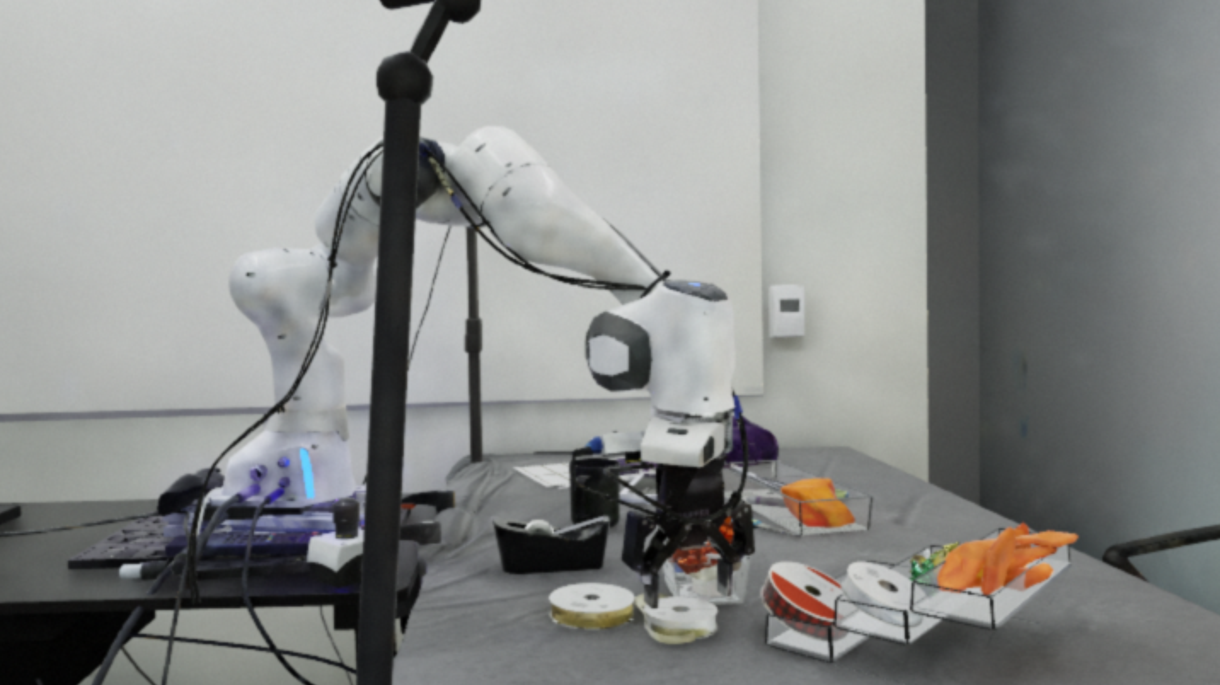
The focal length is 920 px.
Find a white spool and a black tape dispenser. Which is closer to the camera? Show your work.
White spool: pixel (677, 610), depth ≈ 104.7 cm
Black tape dispenser: pixel (523, 546), depth ≈ 123.5 cm
Compare the depths: 104.7 < 123.5
Closer: white spool
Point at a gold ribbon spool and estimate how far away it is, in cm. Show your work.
Position in the image: (569, 602)
Endpoints: (552, 606), (631, 606)
Apparent size = 631 − 552 = 79 px
Actual size ≈ 9.0 cm
Distance from the camera = focal length × actual size ÷ apparent size = 920 × 9.0 ÷ 79 = 104.8 cm
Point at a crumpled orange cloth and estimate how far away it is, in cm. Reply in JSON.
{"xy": [1004, 563], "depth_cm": 89.3}
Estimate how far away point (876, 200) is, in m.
2.188
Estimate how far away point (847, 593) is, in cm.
92.4
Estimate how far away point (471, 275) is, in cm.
204.7
